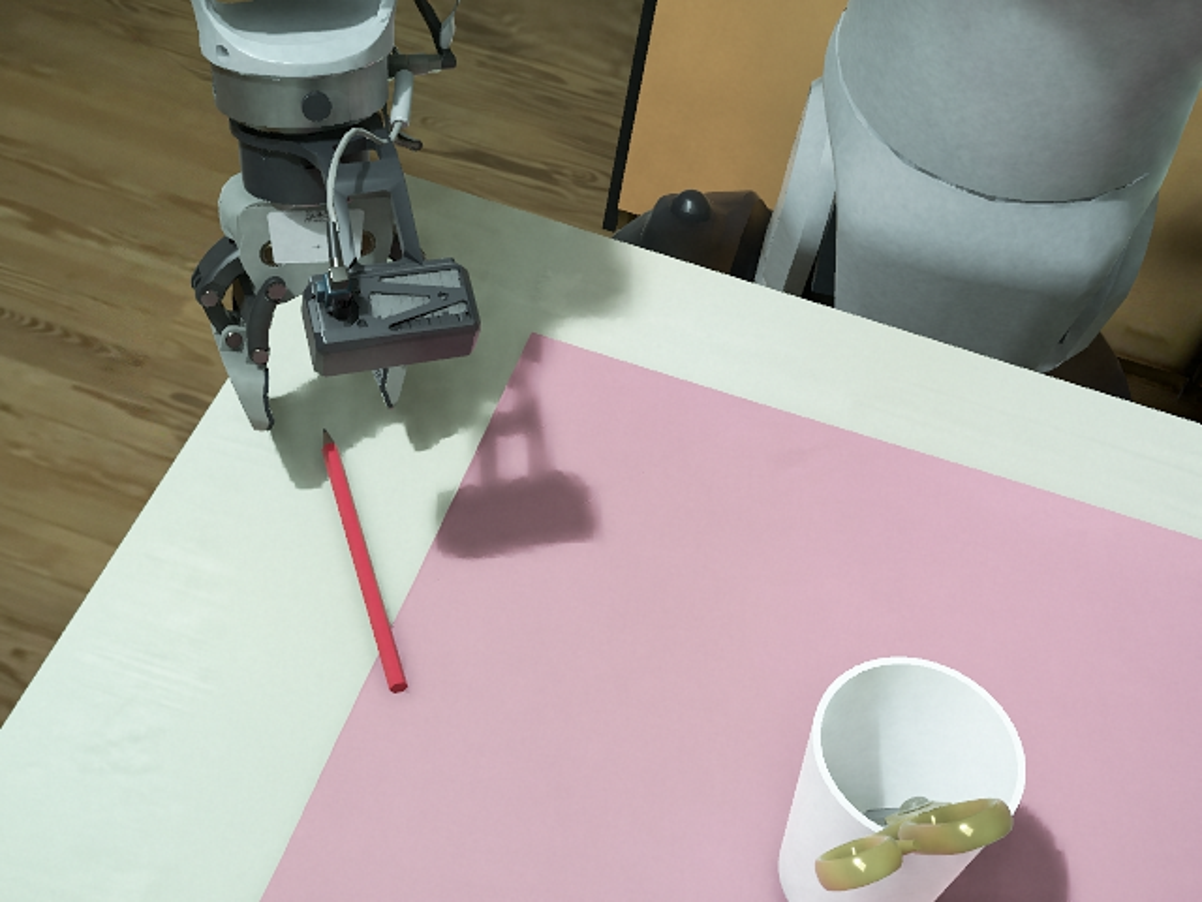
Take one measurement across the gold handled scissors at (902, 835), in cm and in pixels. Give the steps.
True size ≈ 6.6 cm
Opposite edges: (815, 865), (1004, 802)
Size in the image = √((1004 − 815)² + (865 − 802)²) = 199 px
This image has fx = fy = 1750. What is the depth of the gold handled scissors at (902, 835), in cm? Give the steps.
Distance from the camera = focal length × true size ÷ size in the image = 1750 × 6.6 ÷ 199 = 58.0 cm
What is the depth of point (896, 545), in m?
0.875
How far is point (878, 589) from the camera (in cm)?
85.6
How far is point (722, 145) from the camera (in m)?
2.152
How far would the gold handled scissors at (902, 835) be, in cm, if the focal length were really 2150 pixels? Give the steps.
Distance from the camera = focal length × true size ÷ size in the image = 2150 × 6.6 ÷ 199 = 71.3 cm
